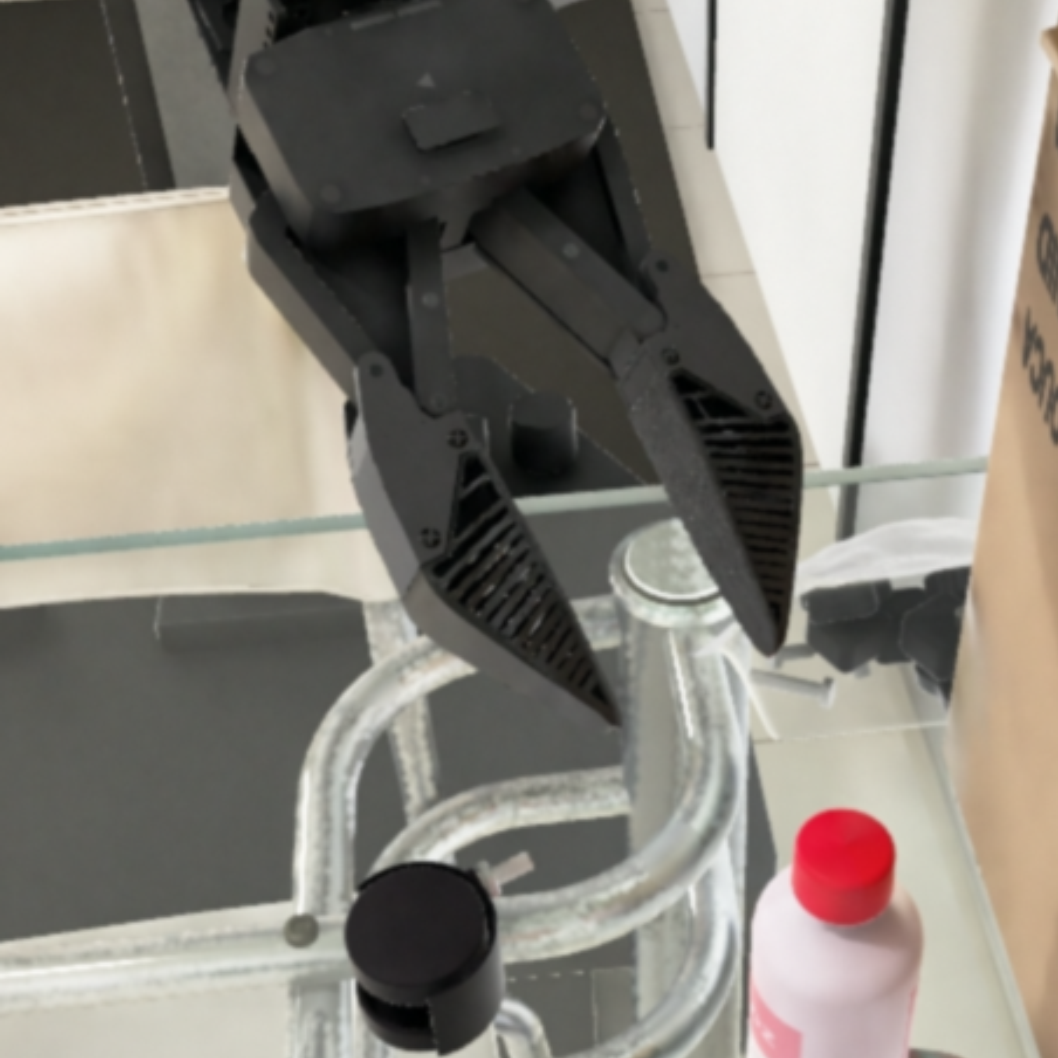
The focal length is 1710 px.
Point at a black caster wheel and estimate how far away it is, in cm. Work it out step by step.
Pixel: (410, 918)
Endpoints: (403, 1050), (446, 863)
Apparent span = sqrt((446 - 403)^2 + (1050 - 863)^2) = 192 px
True span: about 5.1 cm
Distance = focal length * true span / apparent span = 1710 * 5.1 / 192 = 45.4 cm
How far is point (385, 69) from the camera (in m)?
0.396
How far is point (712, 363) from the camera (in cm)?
40.5
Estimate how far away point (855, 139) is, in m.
1.522
